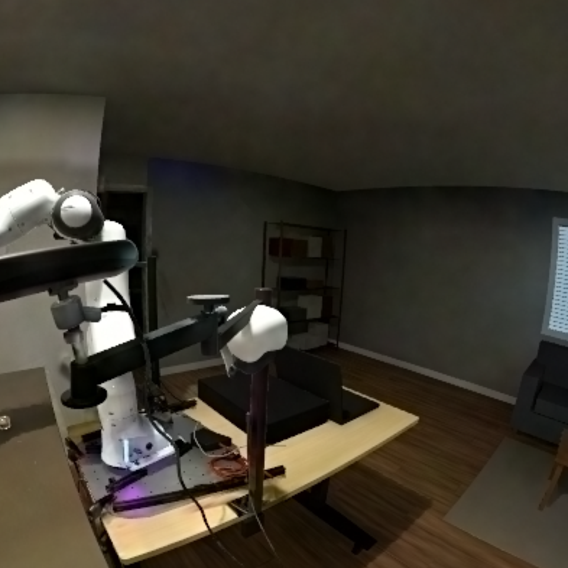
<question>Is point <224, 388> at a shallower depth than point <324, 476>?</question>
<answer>No</answer>
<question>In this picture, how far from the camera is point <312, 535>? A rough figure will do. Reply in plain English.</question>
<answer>I'd say 144 cm.</answer>
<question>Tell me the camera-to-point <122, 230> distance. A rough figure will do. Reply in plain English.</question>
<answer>75 cm or so.</answer>
